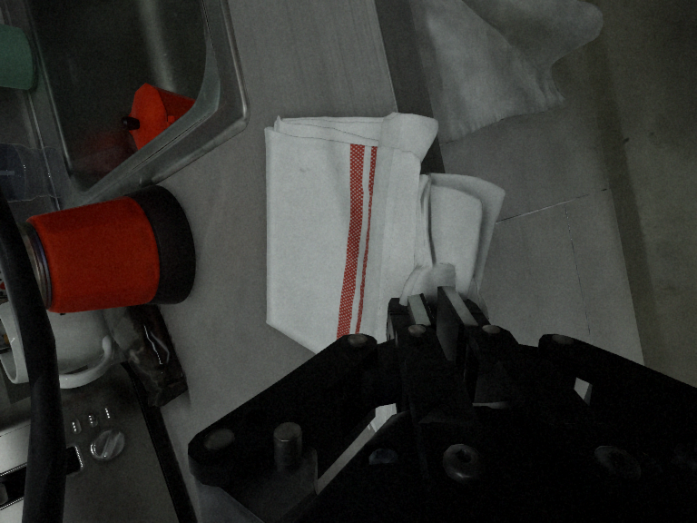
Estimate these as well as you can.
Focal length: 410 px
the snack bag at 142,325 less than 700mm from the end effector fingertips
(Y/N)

Y.

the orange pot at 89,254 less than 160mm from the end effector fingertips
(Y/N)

N.

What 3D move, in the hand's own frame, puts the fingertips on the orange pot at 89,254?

235mm to the left, then 25mm down, then 150mm forward.

